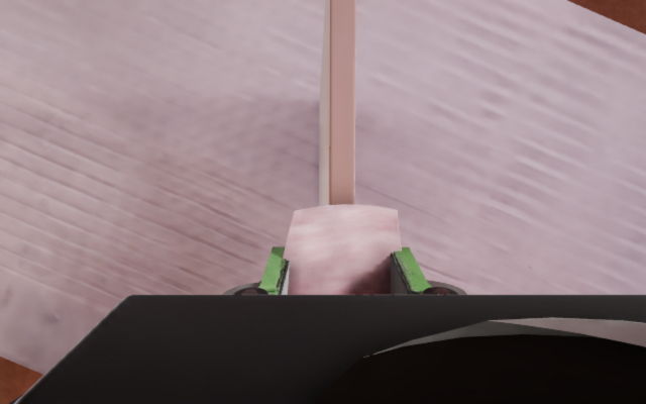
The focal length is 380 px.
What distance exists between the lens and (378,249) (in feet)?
0.49

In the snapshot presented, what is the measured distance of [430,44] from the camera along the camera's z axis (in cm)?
49.8

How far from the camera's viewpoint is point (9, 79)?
50.6cm

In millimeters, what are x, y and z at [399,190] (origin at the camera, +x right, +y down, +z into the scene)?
(103, -16, 509)

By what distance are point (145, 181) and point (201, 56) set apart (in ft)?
0.61

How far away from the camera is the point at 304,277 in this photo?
14.4 cm

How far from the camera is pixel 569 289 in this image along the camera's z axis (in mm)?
516

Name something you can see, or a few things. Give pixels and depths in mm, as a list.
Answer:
- brown wooden board (339, 29): 156 mm

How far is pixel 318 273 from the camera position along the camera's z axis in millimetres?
145

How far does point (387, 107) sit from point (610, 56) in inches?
11.87

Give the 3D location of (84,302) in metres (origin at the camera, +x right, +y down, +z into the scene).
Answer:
(-0.333, 0.140, 0.524)

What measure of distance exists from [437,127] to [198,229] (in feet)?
1.16

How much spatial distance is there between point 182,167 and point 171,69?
13.1 cm

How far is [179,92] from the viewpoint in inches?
19.88

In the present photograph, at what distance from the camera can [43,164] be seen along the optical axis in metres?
0.51
